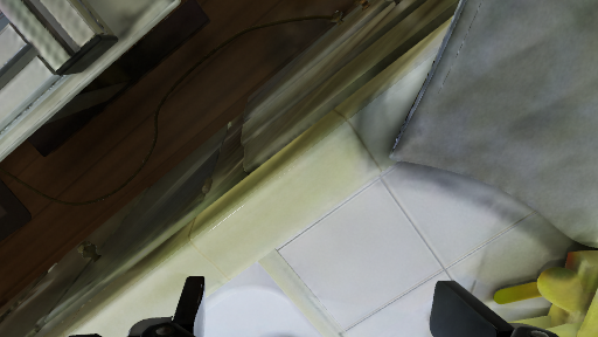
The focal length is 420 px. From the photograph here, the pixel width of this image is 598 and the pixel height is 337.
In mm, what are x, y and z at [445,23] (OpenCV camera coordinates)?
(110, -108, 361)

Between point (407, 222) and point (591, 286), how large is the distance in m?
0.151

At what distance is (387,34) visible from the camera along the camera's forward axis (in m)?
0.507

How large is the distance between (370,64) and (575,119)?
0.170m

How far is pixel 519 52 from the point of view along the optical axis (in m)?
0.322

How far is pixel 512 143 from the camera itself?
34.8cm

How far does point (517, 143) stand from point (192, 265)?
27.4 cm

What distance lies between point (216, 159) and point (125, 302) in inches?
15.42

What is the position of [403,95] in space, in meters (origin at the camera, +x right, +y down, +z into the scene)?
(0.072, -0.050, 0.325)

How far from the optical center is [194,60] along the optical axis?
118.3 cm

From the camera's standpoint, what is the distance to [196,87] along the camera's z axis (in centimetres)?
120.1

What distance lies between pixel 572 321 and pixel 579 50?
0.215 m

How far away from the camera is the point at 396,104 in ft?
1.072

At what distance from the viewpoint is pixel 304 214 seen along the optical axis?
0.347 metres

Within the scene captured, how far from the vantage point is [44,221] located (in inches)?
48.86

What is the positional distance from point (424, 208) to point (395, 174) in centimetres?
4.0

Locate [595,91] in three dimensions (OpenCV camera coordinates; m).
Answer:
(0.209, -0.051, 0.343)

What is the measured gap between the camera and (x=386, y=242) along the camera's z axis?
0.368m
